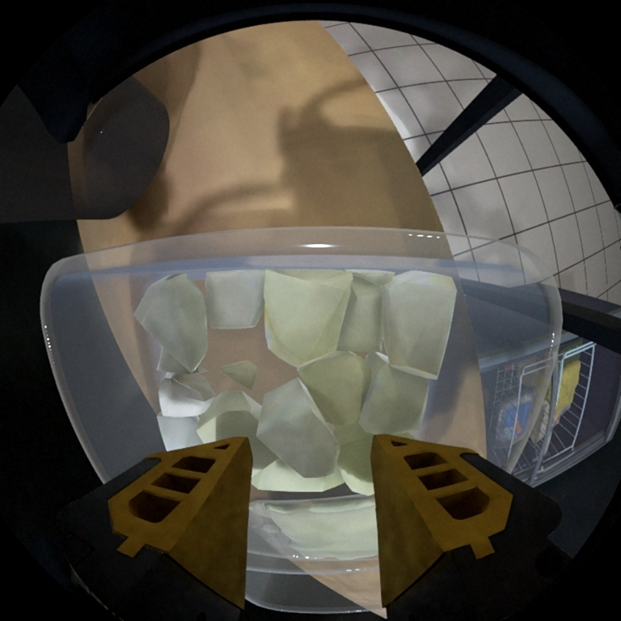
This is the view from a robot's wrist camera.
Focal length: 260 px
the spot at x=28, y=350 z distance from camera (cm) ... 7.2
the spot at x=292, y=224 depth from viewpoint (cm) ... 10.4
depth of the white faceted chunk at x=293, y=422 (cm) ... 8.7
